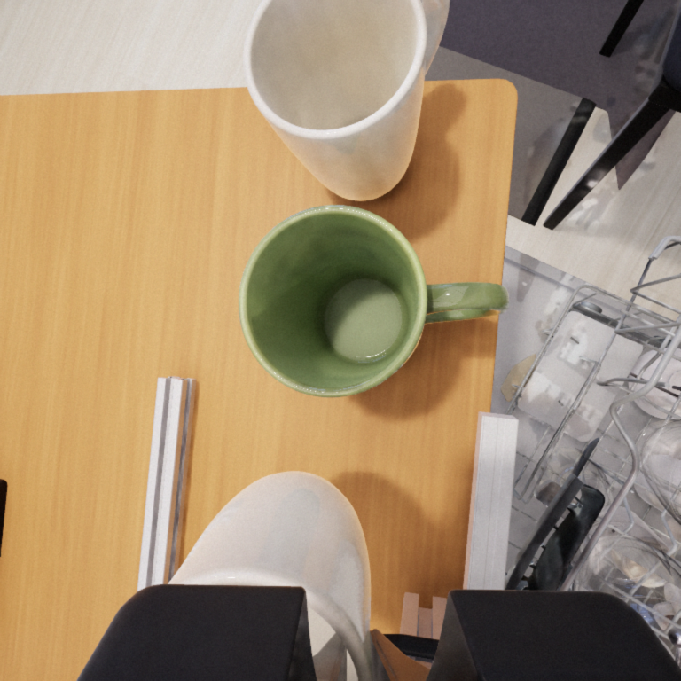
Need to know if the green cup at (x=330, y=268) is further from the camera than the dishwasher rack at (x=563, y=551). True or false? false
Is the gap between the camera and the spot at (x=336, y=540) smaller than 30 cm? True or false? true
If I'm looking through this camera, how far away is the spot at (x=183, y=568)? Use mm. 127
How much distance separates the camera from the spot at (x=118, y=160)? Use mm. 331
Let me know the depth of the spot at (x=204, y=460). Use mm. 309
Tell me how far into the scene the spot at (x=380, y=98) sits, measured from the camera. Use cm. 26.4
